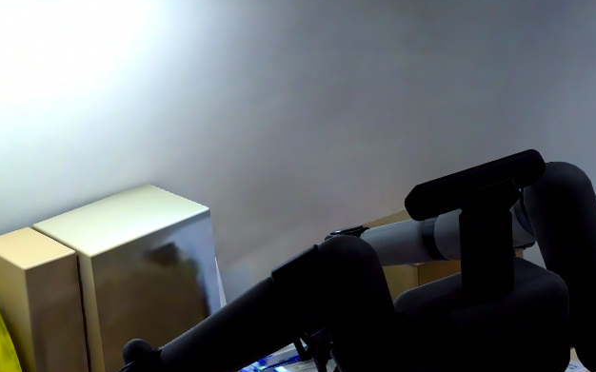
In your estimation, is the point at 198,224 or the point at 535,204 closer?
the point at 535,204

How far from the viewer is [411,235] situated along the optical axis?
10.796 ft

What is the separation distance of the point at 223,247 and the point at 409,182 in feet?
1.20

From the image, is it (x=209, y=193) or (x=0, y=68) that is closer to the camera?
(x=0, y=68)

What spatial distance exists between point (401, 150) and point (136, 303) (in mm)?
637

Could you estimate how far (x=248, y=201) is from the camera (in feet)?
12.85

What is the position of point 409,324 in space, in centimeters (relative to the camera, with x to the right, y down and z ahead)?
(12.5, 15.5, 277.2)

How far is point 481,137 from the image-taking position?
4.15 metres

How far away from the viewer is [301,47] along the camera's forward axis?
389.3 centimetres

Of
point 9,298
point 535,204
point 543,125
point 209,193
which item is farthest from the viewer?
point 543,125

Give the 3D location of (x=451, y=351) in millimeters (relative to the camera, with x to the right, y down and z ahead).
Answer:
(172, 185, 2785)

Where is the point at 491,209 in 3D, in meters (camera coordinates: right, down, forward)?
(0.216, 0.027, 2.779)

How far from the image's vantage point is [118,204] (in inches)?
146.87

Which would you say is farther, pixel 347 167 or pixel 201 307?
pixel 347 167

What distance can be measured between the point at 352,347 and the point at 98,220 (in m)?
1.00

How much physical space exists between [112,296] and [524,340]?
92.0 cm

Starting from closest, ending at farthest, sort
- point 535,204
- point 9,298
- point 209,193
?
point 535,204, point 9,298, point 209,193

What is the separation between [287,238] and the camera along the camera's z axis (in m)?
3.98

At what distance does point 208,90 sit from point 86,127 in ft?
0.71

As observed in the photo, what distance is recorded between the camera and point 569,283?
2894 millimetres

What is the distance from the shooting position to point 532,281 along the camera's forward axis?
285.1cm

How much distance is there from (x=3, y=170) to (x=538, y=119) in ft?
3.34

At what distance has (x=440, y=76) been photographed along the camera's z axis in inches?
160.18
